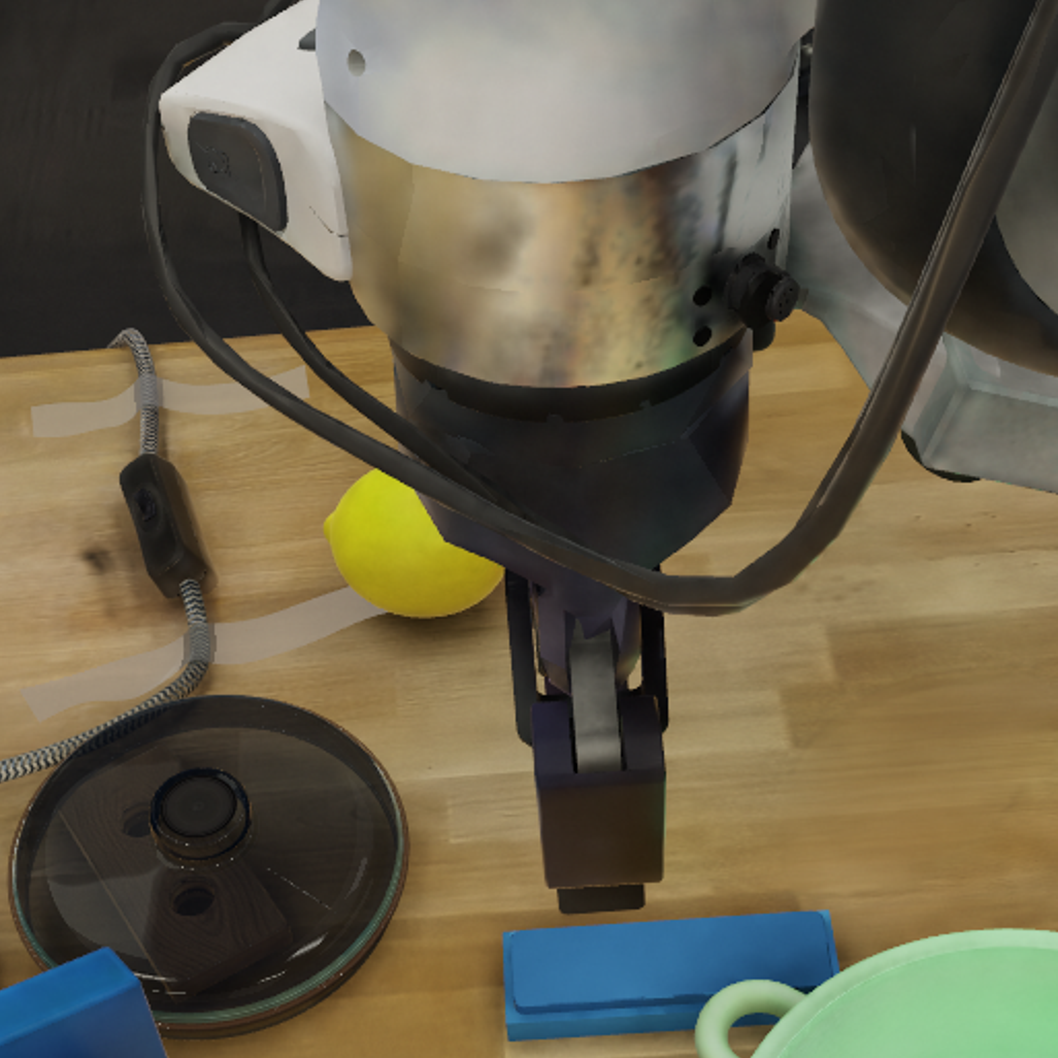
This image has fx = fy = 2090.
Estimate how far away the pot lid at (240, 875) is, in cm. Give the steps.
True size ≈ 11.7 cm
Edge pixels: (51, 771), (375, 949)
Size in pixels = √((375 - 51)² + (949 - 771)²) = 370 px
Distance = focal length · true size / size in pixels = 2090 · 11.7 / 370 = 66.1 cm
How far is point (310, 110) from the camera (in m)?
0.393
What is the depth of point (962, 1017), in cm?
55.8
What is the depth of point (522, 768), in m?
0.668
